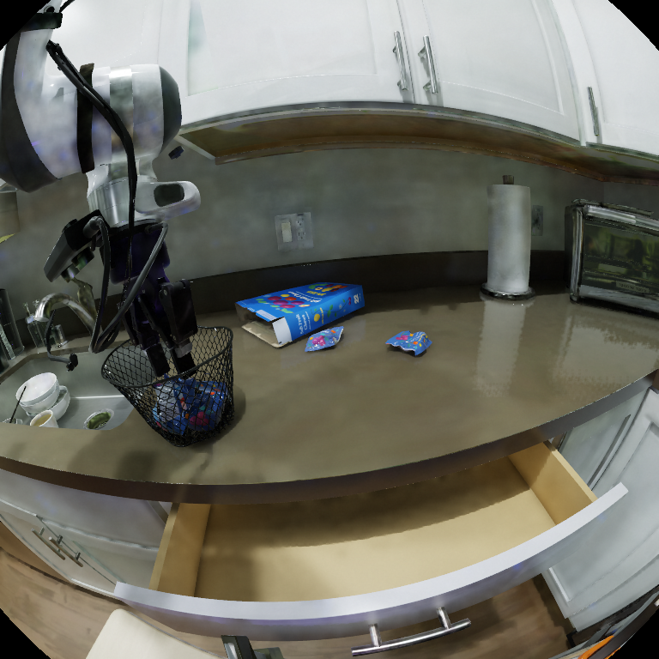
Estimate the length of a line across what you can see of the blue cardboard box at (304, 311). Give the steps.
Actual span ≈ 29.1 cm
Edge pixels: (242, 328), (363, 297)
Span in the image = √((363 - 242)² + (328 - 297)²) = 125 px
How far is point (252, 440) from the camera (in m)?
0.34
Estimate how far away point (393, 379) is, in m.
0.44
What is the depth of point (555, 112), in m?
0.40
